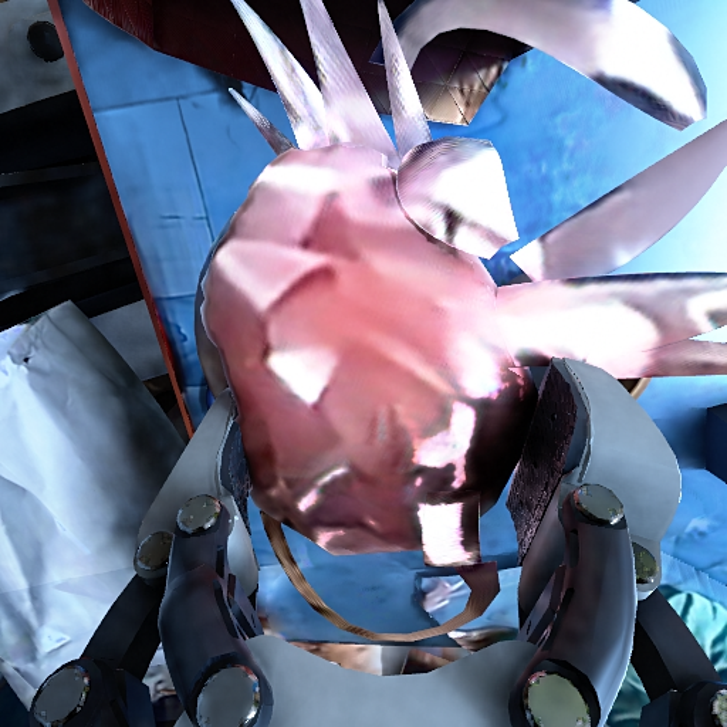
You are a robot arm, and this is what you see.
nearer the camera? the surface at (712, 585) or the surface at (561, 206)

The surface at (561, 206) sits closer.

Farther one, the surface at (479, 6) or the surface at (592, 682)?

The surface at (479, 6), by depth.

What's the depth to the surface at (660, 178)?

Its depth is about 4.2 in.

what depth is the surface at (7, 719) at

Depth: 36.1 in.

Checking: how far is the surface at (301, 34) from my camera right now?

The depth is 8.3 in.

